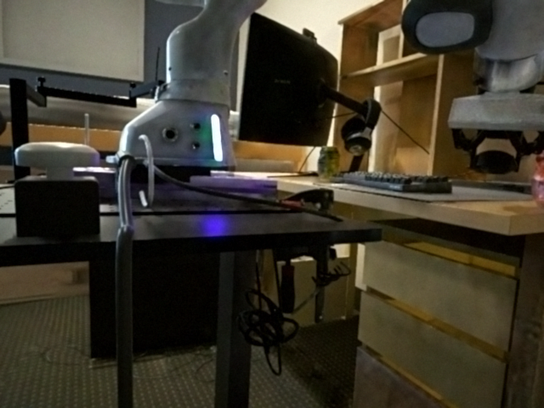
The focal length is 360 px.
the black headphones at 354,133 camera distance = 1.3 m
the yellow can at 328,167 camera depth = 1.2 m
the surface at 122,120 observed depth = 2.0 m
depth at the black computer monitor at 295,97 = 1.3 m
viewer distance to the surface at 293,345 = 1.7 m
